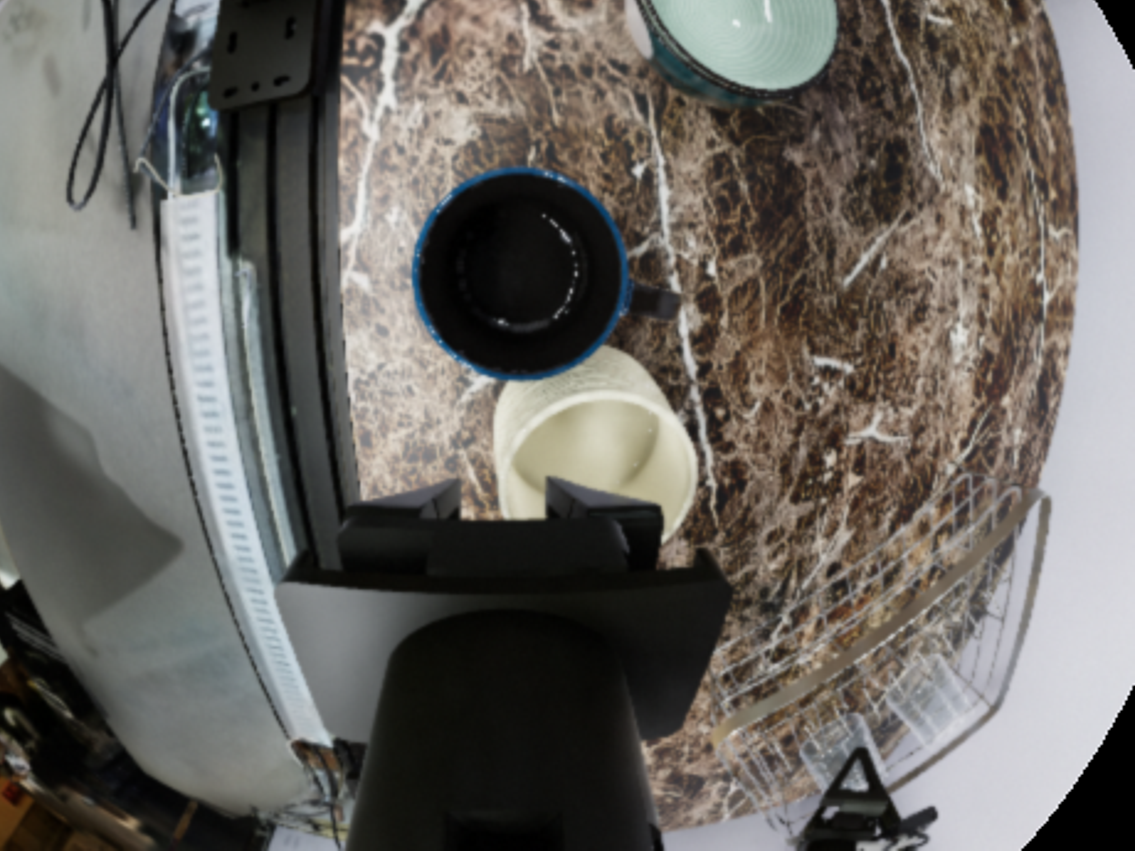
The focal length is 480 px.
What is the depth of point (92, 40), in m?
0.220
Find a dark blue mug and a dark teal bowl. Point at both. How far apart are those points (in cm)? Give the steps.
Dark blue mug: at (553, 299), depth ~ 26.3 cm
Dark teal bowl: at (701, 92), depth ~ 19.7 cm
Difference in the image plane ~ 12.1 cm
Depth difference = 26.3 - 19.7 = 6.6 cm
Total distance = sqrt(difference in the image plane**2 + depth difference**2) = sqrt(12.1**2 + 6.6**2) = 13.8 cm
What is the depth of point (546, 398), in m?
0.210
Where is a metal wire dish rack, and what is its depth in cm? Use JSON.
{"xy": [738, 719], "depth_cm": 22.6}
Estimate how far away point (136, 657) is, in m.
0.376
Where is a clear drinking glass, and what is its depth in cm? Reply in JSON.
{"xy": [941, 696], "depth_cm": 27.1}
